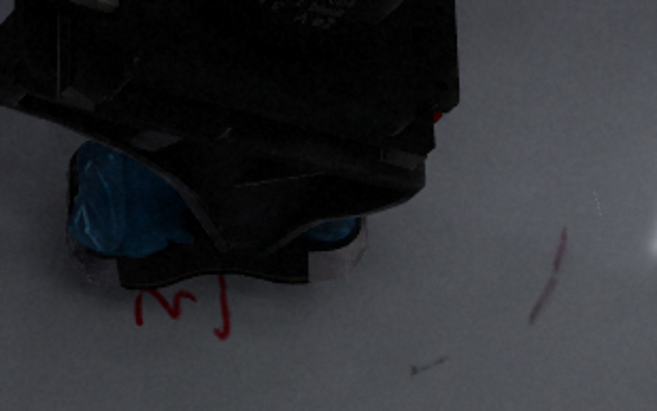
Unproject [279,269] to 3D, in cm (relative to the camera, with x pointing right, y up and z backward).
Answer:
(-1.2, -1.6, -76.3)

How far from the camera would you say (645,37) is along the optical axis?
2.744ft

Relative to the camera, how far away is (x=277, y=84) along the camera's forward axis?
0.651m

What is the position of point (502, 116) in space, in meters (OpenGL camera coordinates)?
(0.047, 0.024, -0.822)

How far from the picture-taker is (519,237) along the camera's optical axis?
0.804 meters

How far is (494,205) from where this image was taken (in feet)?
2.652

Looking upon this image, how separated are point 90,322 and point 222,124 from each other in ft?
0.461

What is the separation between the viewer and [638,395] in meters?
0.781

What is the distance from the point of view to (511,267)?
79.9cm

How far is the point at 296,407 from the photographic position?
77.7cm

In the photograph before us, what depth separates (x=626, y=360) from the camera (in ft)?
2.578

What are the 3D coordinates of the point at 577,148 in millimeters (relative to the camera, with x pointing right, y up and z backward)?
(66, 15, -818)

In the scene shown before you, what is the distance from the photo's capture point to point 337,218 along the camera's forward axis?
28.37 inches
